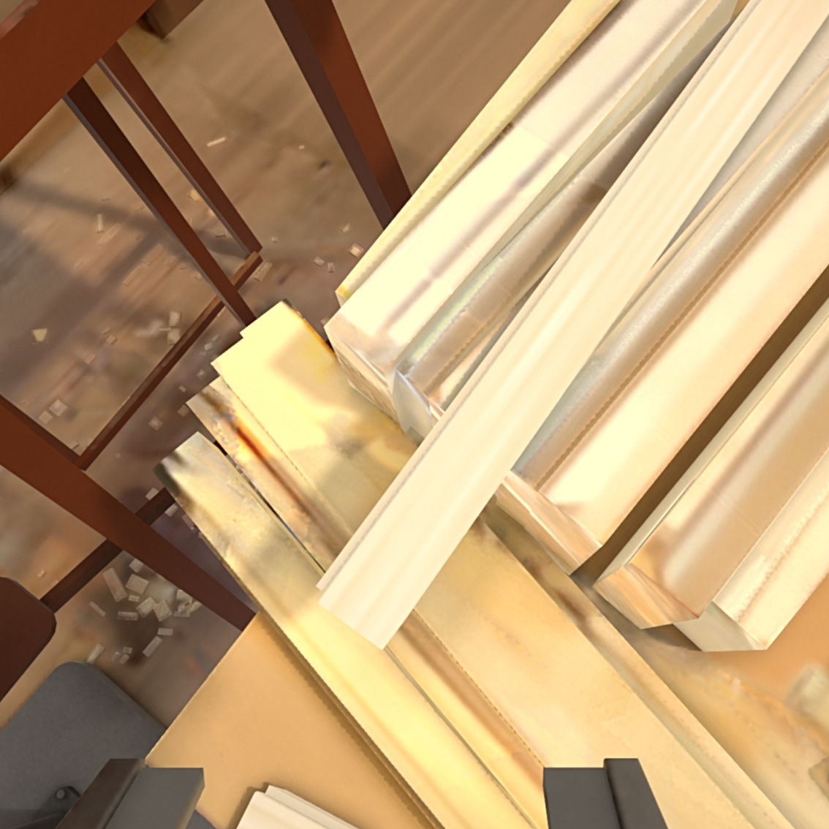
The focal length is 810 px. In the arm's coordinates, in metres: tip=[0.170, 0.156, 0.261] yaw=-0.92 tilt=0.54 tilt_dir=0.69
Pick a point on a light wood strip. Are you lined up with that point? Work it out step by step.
Light wood strip: at (381, 590)
Where the gripper would land: (450, 718)
Offset right in the image: about -0.014 m
Offset up in the image: about 0.038 m
Image right, in the arm's axes = (cos(yaw), sin(yaw)) = (cos(-0.92), sin(-0.92)) = (0.606, -0.796)
Image up, in the arm's axes = (-sin(yaw), cos(yaw)) = (0.796, 0.606)
Move = offset right * image right + offset up * image up = -0.014 * (0.606, -0.796) + 0.038 * (0.796, 0.606) = (0.022, 0.034) m
Goal = tip + move = (0.170, 0.156) + (0.022, 0.034) = (0.192, 0.190) m
Length of the move = sqrt(0.022^2 + 0.034^2) = 0.040 m
Lined up (within 0.02 m)? 0.040 >= 0.02, so no
